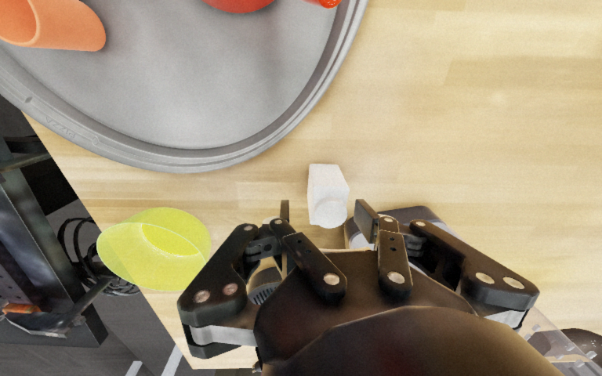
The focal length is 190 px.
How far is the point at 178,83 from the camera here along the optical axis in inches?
6.77

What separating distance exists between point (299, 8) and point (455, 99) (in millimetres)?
169

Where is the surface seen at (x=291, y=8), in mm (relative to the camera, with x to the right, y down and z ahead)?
(-7, -142, 148)

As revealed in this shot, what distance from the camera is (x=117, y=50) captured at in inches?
6.26

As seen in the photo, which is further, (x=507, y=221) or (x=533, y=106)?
(x=507, y=221)

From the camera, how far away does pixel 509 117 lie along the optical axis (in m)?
0.196

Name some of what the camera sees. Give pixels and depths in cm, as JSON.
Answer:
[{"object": "white small bottle", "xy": [322, 174], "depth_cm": 19.1}, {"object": "yellow bowl", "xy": [135, 250], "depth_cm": 25.5}]

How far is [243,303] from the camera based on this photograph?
0.073 meters

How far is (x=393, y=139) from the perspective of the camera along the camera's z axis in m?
0.205

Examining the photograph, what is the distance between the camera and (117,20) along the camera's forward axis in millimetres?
150

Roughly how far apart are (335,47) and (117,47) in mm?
183

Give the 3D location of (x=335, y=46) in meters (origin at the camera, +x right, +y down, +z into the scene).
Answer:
(0.029, -0.117, 0.155)

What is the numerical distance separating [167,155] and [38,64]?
0.388 ft

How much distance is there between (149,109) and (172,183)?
84mm

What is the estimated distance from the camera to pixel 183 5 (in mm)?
146

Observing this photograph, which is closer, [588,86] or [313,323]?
[313,323]

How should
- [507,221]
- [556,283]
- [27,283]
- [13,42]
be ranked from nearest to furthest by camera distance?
1. [13,42]
2. [507,221]
3. [27,283]
4. [556,283]

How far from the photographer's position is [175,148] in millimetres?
201
